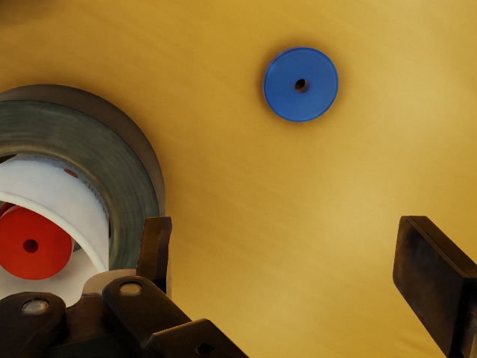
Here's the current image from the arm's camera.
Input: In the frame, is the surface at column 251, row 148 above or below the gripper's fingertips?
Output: above
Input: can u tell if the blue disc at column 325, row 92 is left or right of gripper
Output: right
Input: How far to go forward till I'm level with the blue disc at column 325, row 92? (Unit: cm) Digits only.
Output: 12.5
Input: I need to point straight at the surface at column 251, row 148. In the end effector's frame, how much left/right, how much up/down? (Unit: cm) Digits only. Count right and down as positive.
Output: (0.8, 1.3)
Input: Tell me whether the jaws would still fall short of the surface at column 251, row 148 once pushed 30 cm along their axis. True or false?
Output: false
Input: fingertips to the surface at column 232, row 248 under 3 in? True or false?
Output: false
